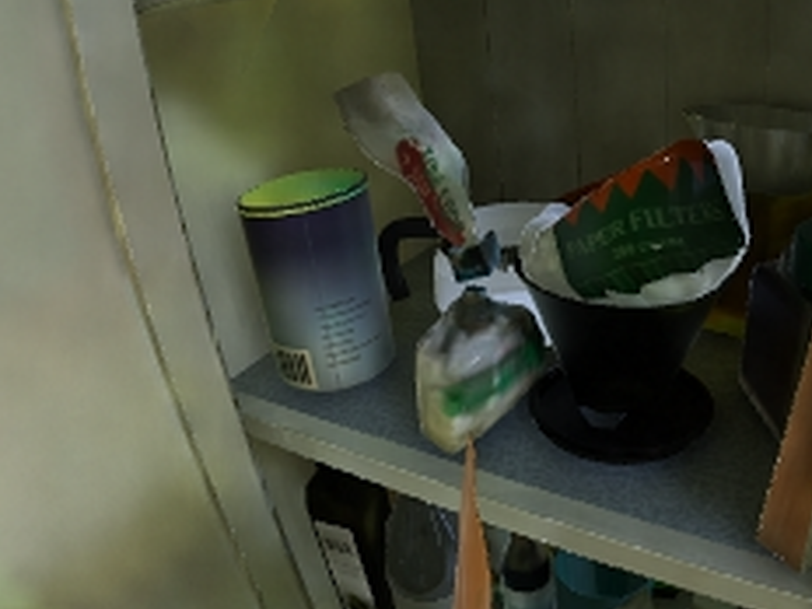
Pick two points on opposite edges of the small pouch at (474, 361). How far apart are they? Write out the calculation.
Actual span ≈ 8.8 cm
Endpoints: (420, 416), (528, 308)
Span in the image = √((528 − 420)² + (416 − 308)²) = 153 px
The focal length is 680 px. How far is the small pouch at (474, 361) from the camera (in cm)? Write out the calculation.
Depth = focal length × actual span ÷ span in the image = 680 × 8.8 ÷ 153 = 39.1 cm
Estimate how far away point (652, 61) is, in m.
0.471
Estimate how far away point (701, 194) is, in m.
0.284
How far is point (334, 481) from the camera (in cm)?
51.9
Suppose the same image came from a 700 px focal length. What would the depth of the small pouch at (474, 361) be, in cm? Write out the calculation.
Depth = focal length × actual span ÷ span in the image = 700 × 8.8 ÷ 153 = 40.3 cm
